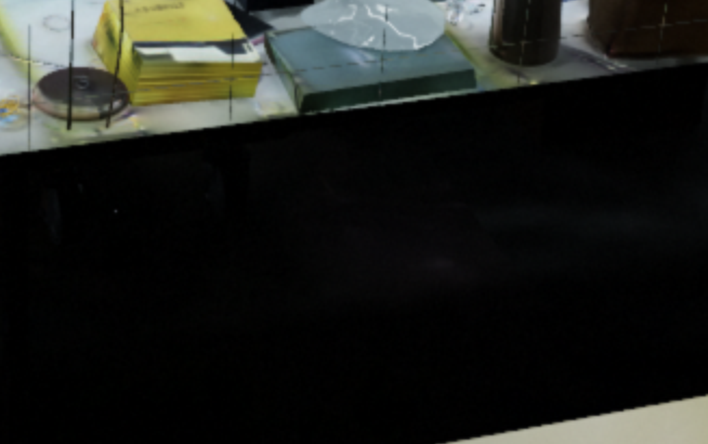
the point at [37, 308] observed depth (m): 4.67
the point at [213, 234] vs the point at [46, 122] nearer camera: point at [46, 122]
depth at the point at [505, 96] (m): 4.07
estimated depth of the point at [200, 126] (m): 3.86
